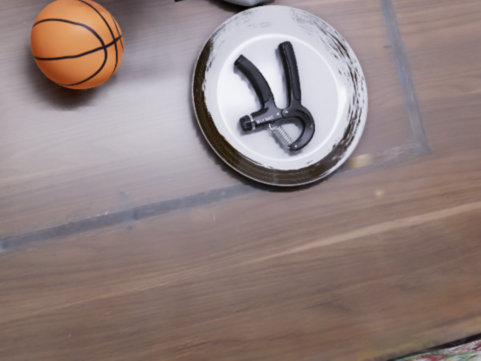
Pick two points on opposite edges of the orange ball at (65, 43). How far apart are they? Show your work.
Physical span ≈ 11.5 cm
Edge pixels: (30, 43), (123, 43)
Apparent span = 123 - 30 = 93 px
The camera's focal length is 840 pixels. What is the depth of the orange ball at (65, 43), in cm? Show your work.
Distance = focal length * physical span / apparent span = 840 * 11.5 / 93 = 103.9 cm
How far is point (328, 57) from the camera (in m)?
1.226
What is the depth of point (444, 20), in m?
1.294
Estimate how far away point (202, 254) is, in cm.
112.8
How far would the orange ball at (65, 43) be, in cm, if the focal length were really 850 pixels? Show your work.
Distance = focal length * physical span / apparent span = 850 * 11.5 / 93 = 105.1 cm
